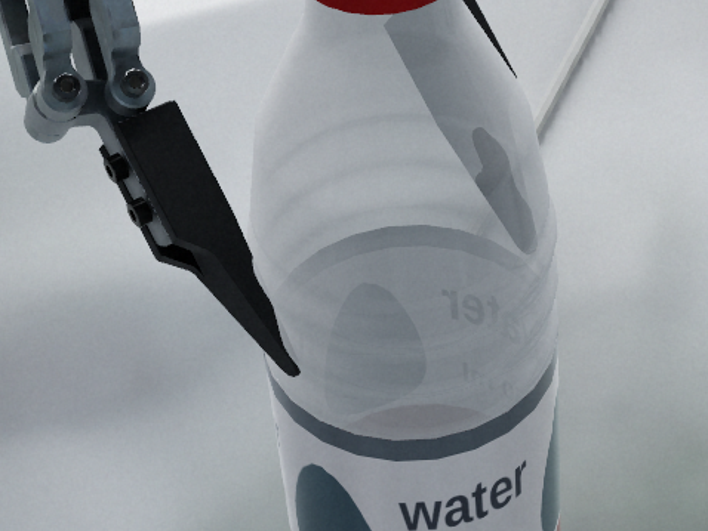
- how about the point at x=522, y=530, is it farther than 800 millimeters from the camera
Write 1 for yes and 0 for no.
= 0
- what depth is the point at x=369, y=482 at
Answer in mm.
= 430
- Looking at this photo, is the point at x=556, y=73 or the point at x=132, y=17 farther from where the picture was taken?
= point at x=556, y=73
- For this image, determine the depth of the point at x=520, y=515. Answer in mm.
= 447
- Check whether the distance from the camera to the point at x=116, y=21 is below 700 millimeters. Write 1 for yes and 0 for no.
= 1
